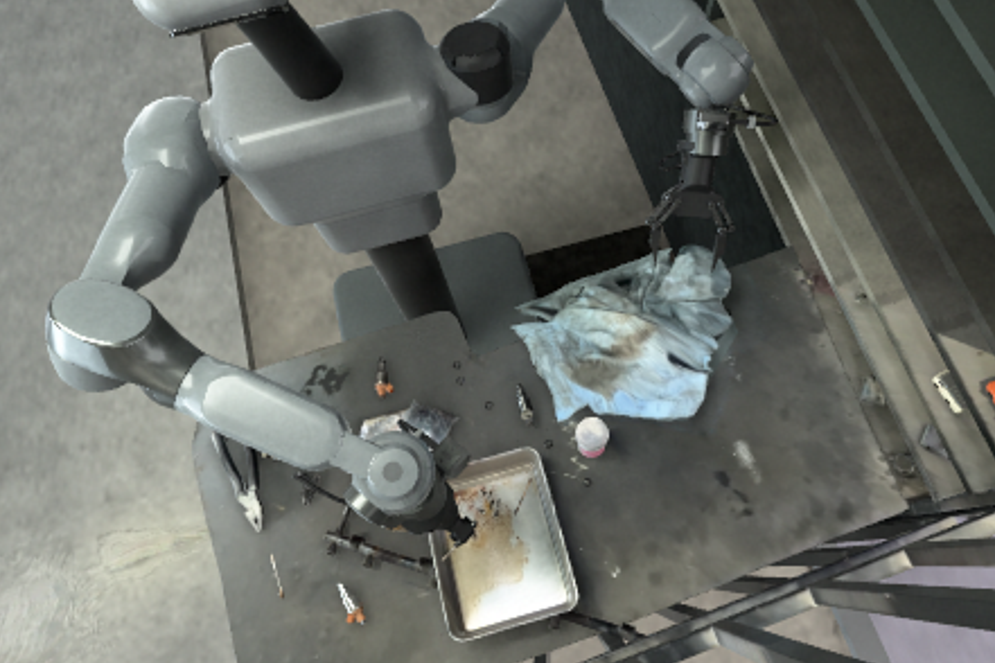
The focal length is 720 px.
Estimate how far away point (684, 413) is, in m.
1.213
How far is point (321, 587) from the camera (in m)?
1.183
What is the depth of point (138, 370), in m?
0.761
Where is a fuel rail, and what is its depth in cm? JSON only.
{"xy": [353, 542], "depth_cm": 118.3}
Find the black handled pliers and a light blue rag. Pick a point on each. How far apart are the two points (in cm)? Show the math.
Black handled pliers: pixel (247, 504), depth ≈ 121.7 cm
Light blue rag: pixel (626, 325), depth ≈ 121.8 cm
Gap across the image ≈ 70.7 cm
Depth gap = 121.8 - 121.7 = 0.1 cm
Straight-line distance = sqrt(gap across the image^2 + depth gap^2) = sqrt(70.7^2 + 0.1^2) = 70.7 cm
